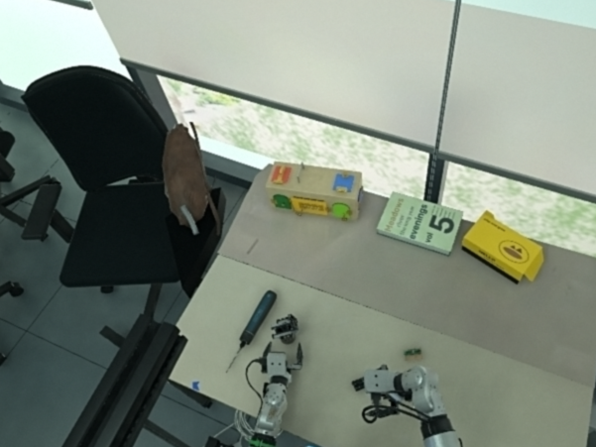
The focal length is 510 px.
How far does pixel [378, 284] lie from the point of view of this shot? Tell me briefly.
Approximately 1.60 m.
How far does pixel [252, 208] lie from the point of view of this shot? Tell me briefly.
Approximately 1.83 m.
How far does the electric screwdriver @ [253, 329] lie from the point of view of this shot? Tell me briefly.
Approximately 1.54 m.
